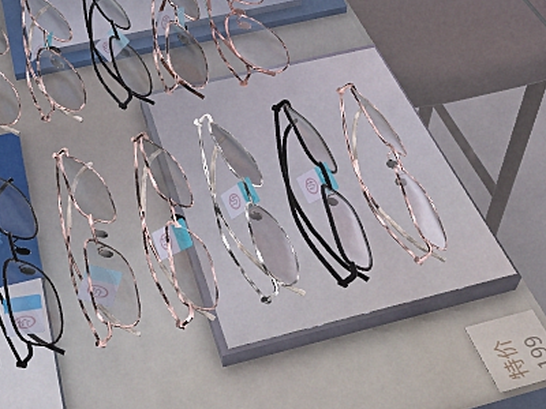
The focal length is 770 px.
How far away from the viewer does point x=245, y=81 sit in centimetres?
48
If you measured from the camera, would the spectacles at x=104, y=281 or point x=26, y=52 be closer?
spectacles at x=104, y=281
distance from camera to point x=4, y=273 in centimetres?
37
